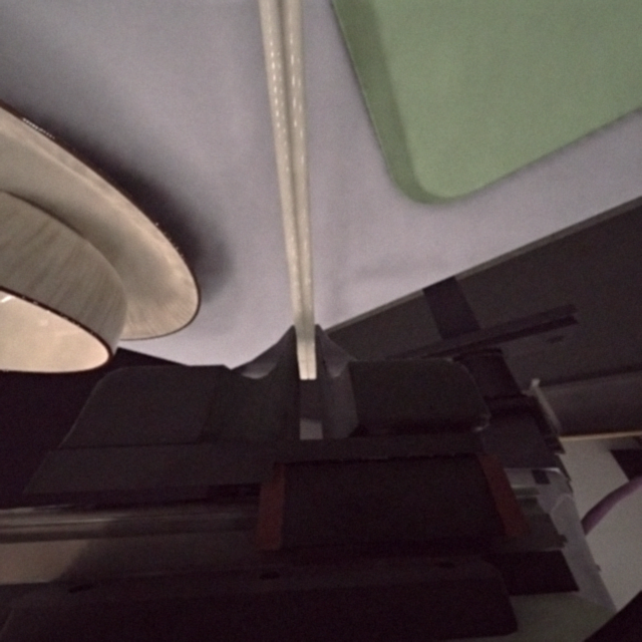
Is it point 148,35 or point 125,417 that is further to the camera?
point 148,35

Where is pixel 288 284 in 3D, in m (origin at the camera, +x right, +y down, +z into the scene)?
(-0.028, -0.031, 0.185)

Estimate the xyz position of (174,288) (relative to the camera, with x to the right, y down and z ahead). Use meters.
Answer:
(-0.104, -0.023, 0.153)

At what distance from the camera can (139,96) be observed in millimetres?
88

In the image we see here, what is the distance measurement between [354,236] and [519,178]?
0.310 feet

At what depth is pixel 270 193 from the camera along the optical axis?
0.122 metres

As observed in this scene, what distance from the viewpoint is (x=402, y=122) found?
0.089m

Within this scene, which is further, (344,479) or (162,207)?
(162,207)

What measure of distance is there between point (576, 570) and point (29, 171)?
16.67 inches

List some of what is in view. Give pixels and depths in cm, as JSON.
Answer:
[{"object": "white chopstick", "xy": [304, 231], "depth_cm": 8.6}]

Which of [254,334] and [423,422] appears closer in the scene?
[423,422]

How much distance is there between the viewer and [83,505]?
1.31 inches

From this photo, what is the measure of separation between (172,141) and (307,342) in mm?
126

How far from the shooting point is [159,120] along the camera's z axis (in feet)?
0.308

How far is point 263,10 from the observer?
46 millimetres

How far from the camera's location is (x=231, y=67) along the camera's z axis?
0.270 ft

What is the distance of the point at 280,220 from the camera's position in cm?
13.6

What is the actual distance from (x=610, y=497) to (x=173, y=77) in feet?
1.369
